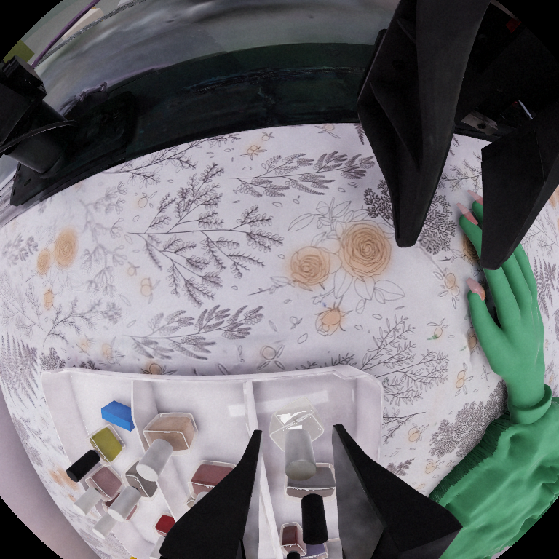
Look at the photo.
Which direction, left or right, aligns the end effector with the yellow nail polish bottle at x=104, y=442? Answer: Easy: left.
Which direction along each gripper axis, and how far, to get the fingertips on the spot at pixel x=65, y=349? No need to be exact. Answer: The move is 21 centimeters to the left, 2 centimeters up and 6 centimeters forward.
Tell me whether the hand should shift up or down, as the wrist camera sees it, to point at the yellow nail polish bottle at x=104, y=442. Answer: It has to go down to point at the yellow nail polish bottle at x=104, y=442.
